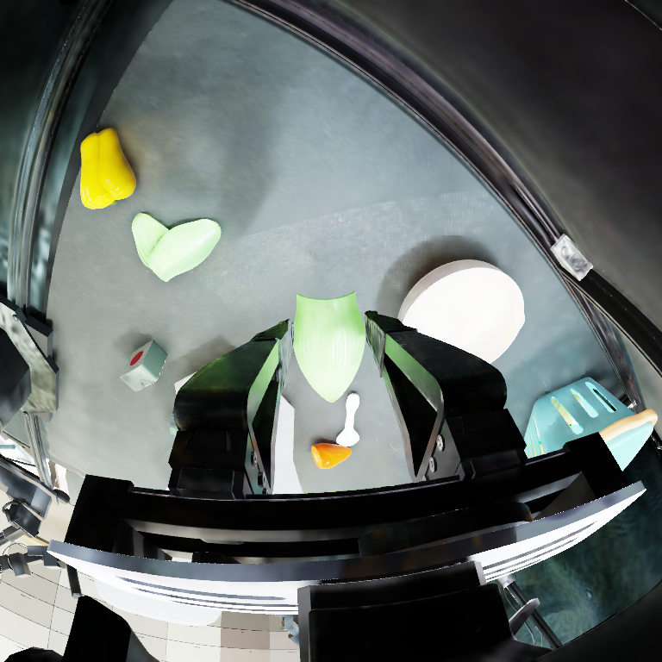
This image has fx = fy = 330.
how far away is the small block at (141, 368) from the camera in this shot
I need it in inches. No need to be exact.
Depth: 10 in.
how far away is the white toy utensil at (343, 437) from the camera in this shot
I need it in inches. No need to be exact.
Depth: 15 in.
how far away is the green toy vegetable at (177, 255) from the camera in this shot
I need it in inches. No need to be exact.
Depth: 9 in.
